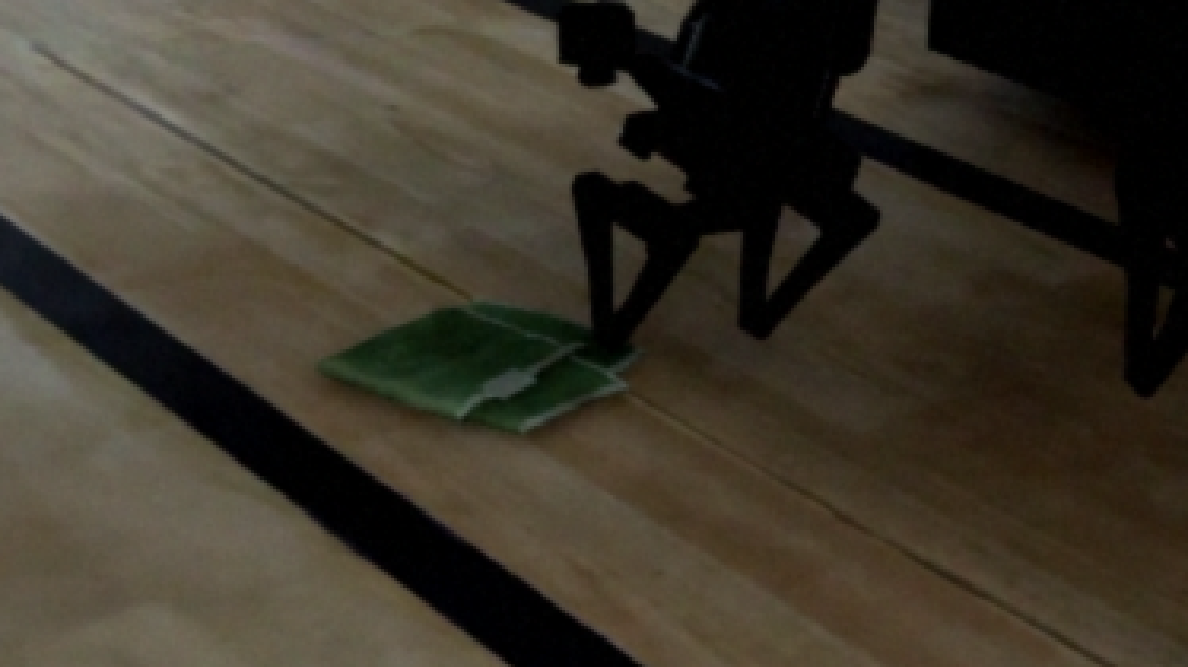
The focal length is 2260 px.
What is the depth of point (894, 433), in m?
1.00
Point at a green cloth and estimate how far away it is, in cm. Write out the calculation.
Pixel: (424, 357)
Edges: (362, 341), (628, 389)
Apparent span = √((628 − 362)² + (389 − 341)²) = 270 px
Physical span ≈ 12.6 cm
Distance from the camera = focal length × physical span / apparent span = 2260 × 12.6 / 270 = 105.5 cm
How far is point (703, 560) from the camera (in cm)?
89.9
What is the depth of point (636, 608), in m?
0.87
